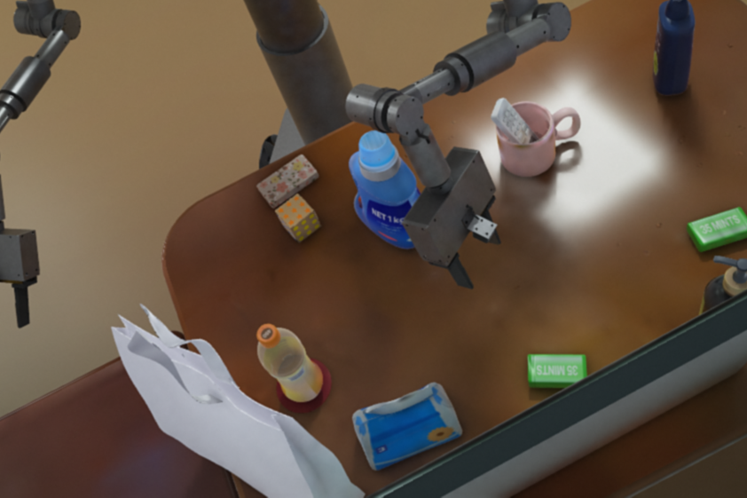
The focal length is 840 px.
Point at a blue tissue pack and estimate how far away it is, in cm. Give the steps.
Pixel: (413, 421)
Edges: (361, 443), (452, 405)
Apparent size = √((452 - 361)² + (443 - 405)²) = 99 px
Actual size ≈ 14.5 cm
Depth = focal length × actual size / apparent size = 840 × 14.5 / 99 = 123.0 cm
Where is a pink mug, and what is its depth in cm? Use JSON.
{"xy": [543, 123], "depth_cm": 148.8}
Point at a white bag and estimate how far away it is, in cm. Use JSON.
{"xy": [276, 465], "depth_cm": 107.7}
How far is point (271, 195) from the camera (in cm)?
160.5
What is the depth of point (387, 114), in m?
1.08
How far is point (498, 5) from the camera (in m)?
1.36
